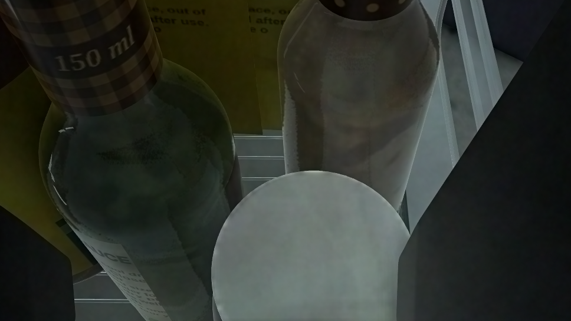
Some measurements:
From the hand's current position, the spot at column 121, row 176 is to the left.
The gripper's remaining advance to be level with the spot at column 121, row 176 is three centimetres.
For a straight-on approach to the spot at column 404, row 16, shift the end effector four centimetres to the right and four centimetres up.
The approach depth from the fingertips to the spot at column 404, row 16 is about six centimetres.
